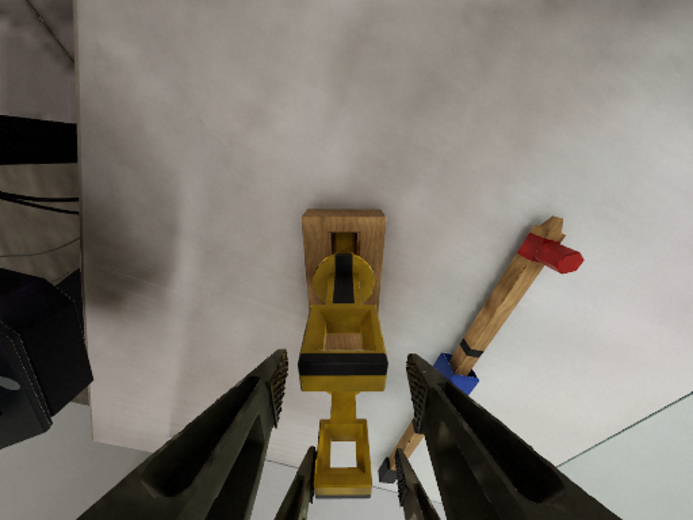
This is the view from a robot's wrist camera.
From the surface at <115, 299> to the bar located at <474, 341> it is 14.6 inches.
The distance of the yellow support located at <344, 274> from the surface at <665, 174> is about 10.7 inches.
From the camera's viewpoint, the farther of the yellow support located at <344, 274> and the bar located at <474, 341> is the bar.
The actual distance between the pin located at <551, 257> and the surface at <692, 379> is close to 14.2 inches.
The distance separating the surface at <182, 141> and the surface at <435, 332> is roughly 11.6 inches.
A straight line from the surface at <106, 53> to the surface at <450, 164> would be 9.7 inches long.
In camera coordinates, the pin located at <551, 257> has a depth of 6.4 inches.
